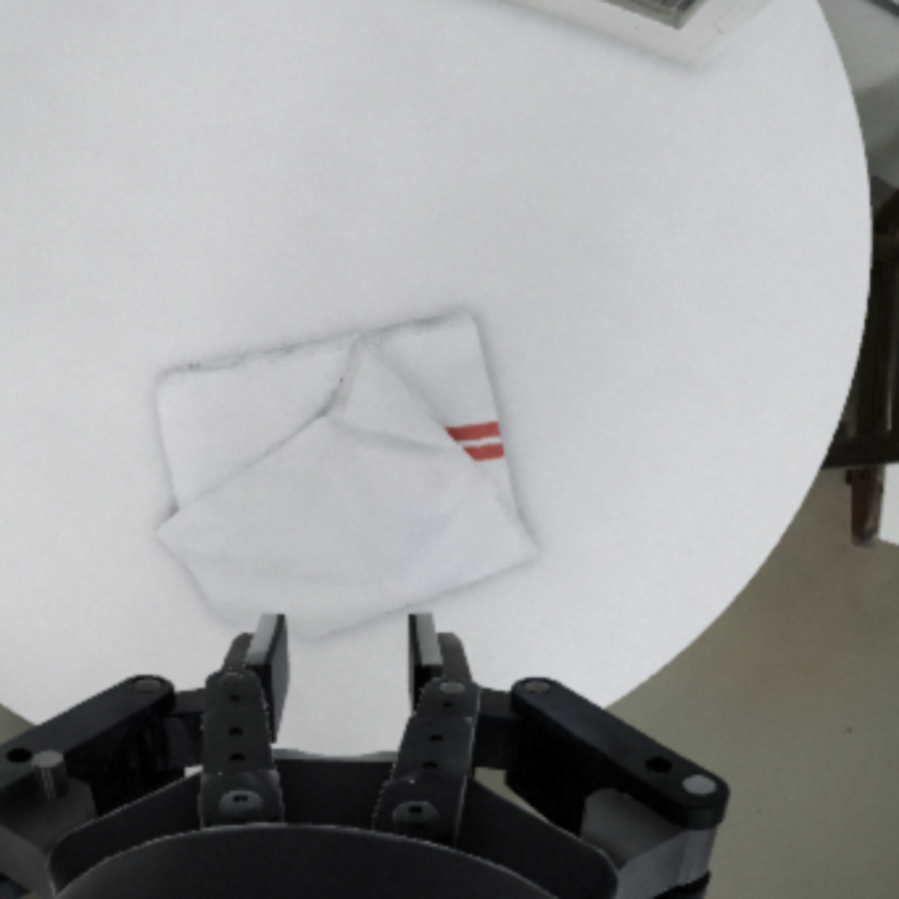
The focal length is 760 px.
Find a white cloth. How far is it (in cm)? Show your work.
Position in the image: (307, 449)
Endpoints: (158, 527), (500, 435)
Size in the image = √((500 - 158)² + (527 - 435)²) = 354 px
Actual size ≈ 23.4 cm
Depth = focal length · actual size / size in the image = 760 · 23.4 / 354 = 50.2 cm
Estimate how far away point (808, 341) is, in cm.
51.1
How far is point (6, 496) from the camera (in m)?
0.489
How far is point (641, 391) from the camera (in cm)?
50.5
